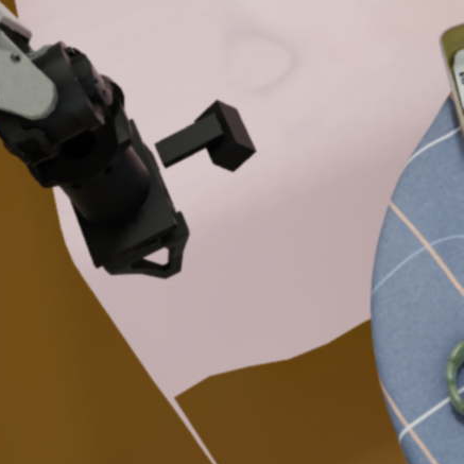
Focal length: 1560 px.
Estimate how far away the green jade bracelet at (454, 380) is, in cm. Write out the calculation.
Actual size ~ 4.5 cm
Endpoints: (454, 347), (454, 407)
Size in pixels = 407 - 347 = 60 px
Distance = focal length * actual size / size in pixels = 1560 * 4.5 / 60 = 117.0 cm
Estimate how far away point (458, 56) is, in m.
1.250
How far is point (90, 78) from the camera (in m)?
1.004
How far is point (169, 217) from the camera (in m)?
1.094
